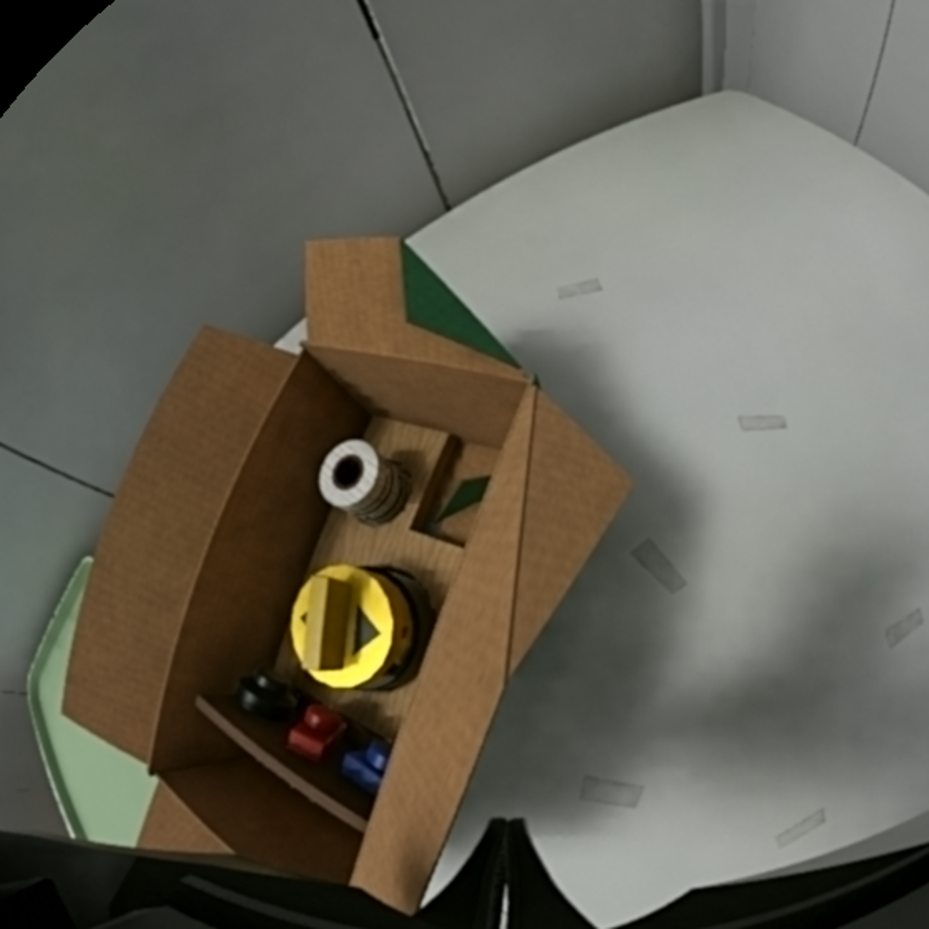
The label roll at column 343, row 479 has a depth from the camera of 9 inches.
Between the point at column 680, row 579 and the yellow disc at column 341, row 620, my fingertips are closest to the yellow disc at column 341, row 620.
The point at column 552, row 747 is located 4 inches from the end effector's fingertips.
The vertical component of the point at column 200, row 592's offset from the gripper axis, in the wrist image, is 2 inches up.
From where the picture was taken, the point at column 200, row 592 is about 7 inches away.
You point straight at the label roll at column 343, row 479 after moving 3 inches to the left and 4 inches up.
